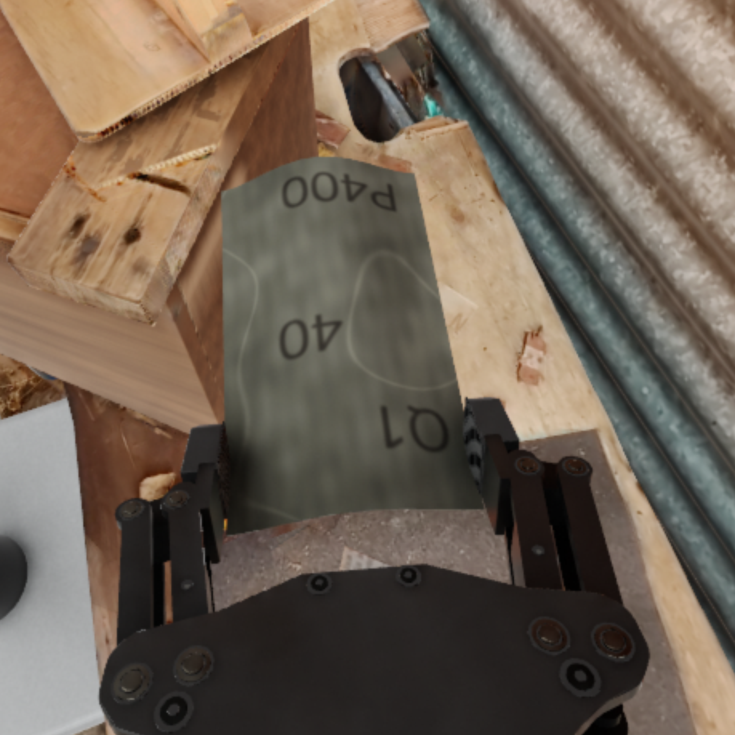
How far must the arm move sideways so the gripper is aligned with the light wooden board at column 204, row 4? Use a full sentence.
=> With respect to the gripper tips, the lateral displacement of the light wooden board at column 204, row 4 is 4.6 cm left.
State the distance between the gripper fingertips and the small veneer scrap at column 532, row 359. Use a full sentence.
=> Distance from the claw tips to the small veneer scrap at column 532, row 359 is estimated at 33.7 cm.
How far ahead of your fingertips is the light wooden board at column 204, row 4, counting only the way the gripper faces? Use a full sentence.
=> The forward distance from the fingertips along the gripper's pointing direction to the light wooden board at column 204, row 4 is 15.0 cm.
you need to point at the light wooden board at column 204, row 4 - up or down in your camera picture? Use a full sentence.
=> For pointing at the light wooden board at column 204, row 4, the required shift in the wrist image is up.
